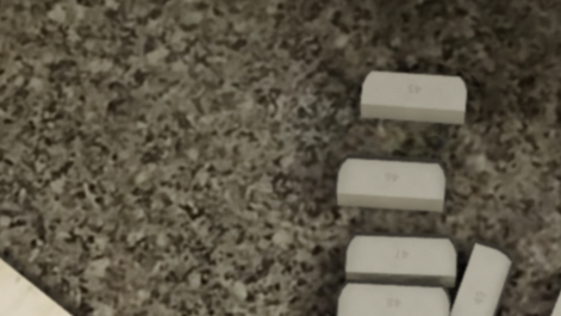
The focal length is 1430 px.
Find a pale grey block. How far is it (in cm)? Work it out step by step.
Location: (403, 178)
Opposite edges: (336, 178), (446, 185)
Size in pixels = sqrt((446 - 336)^2 + (185 - 178)^2) = 110 px
Physical size ≈ 6.9 cm
Distance from the camera = focal length * physical size / size in pixels = 1430 * 6.9 / 110 = 89.7 cm
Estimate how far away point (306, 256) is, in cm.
90.1
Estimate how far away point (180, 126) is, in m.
0.943
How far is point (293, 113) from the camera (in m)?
0.940
